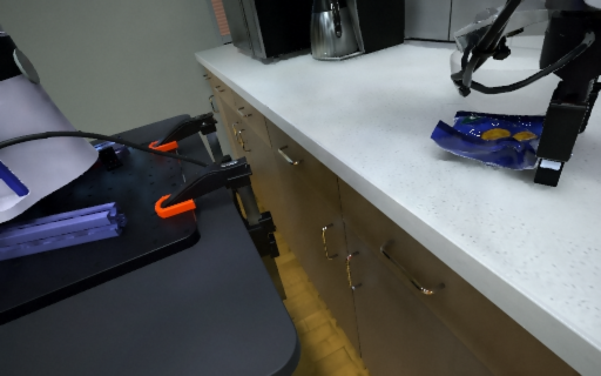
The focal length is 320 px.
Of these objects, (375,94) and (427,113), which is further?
(375,94)

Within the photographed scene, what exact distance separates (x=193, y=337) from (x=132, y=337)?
0.047 meters

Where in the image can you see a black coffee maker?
(371, 25)

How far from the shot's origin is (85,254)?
29.5 cm

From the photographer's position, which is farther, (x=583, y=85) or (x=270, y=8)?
(x=270, y=8)

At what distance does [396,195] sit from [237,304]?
0.238 meters

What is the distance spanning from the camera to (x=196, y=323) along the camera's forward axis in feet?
0.737

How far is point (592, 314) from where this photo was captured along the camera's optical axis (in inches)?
9.09

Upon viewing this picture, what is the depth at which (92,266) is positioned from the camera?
0.278 meters

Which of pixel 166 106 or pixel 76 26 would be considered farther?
pixel 166 106

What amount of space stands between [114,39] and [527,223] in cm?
190.0

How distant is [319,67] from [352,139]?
21.28 inches

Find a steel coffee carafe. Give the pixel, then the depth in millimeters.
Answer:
(335, 22), 913 millimeters

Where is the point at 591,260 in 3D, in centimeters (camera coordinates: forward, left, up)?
(26.7, -24.7, -6.1)

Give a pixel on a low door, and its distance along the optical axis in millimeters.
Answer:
(304,209), 929 millimeters

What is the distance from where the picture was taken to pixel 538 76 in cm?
24.8

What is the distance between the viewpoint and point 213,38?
1.769 meters

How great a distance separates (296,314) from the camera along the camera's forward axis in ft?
4.160

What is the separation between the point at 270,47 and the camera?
112.8cm

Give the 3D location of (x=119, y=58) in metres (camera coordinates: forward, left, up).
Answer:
(1.634, 0.941, 0.673)
